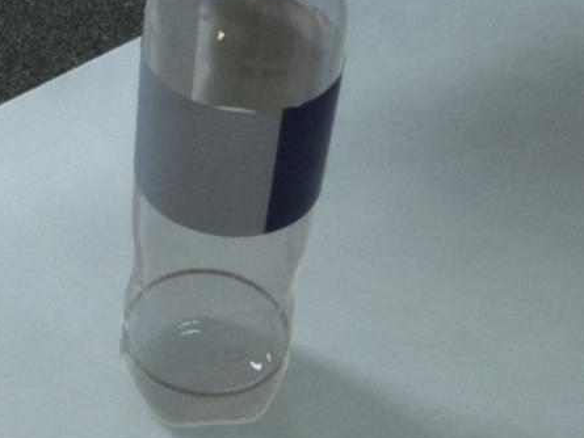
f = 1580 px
How far do you reckon the spot at pixel <437, 255> is from the water bottle near <246, 143>?
~0.196 m
How far do you reckon the spot at pixel <394, 143> is from the spot at pixel <55, 312>?
~0.175 m
How far do you reckon the spot at pixel <30, 391> is from the spot at pixel <396, 42>?
~0.264 m
How far do you reckon the spot at pixel <382, 357> is from the spot at pixel <452, 409>?
~0.033 m
distance camera the water bottle near <246, 143>
~0.462 m
Camera distance of the spot at pixel <396, 42>?
~0.737 m
How far off is the spot at pixel <55, 312> from whoever took this picture?
~0.595 m
Please report the distance between the lens and the spot at pixel <30, 391>.
~0.567 m
